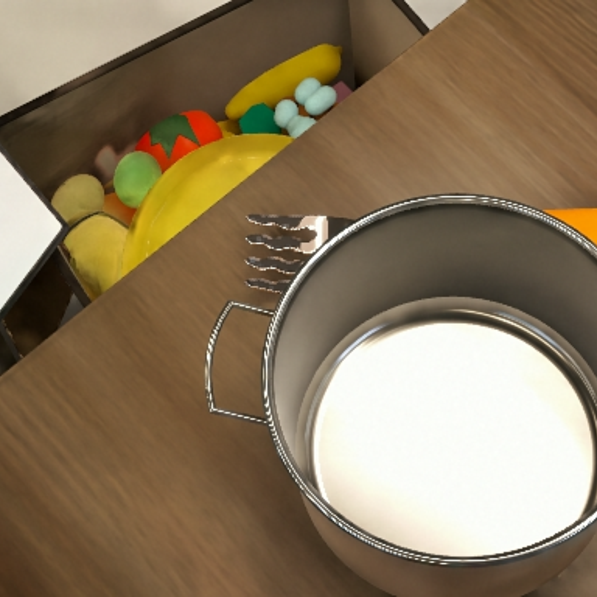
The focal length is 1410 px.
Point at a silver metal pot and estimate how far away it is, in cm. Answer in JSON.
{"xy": [510, 336], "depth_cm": 41.1}
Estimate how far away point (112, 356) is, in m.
0.417
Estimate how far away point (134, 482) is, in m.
0.401
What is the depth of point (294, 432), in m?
0.393
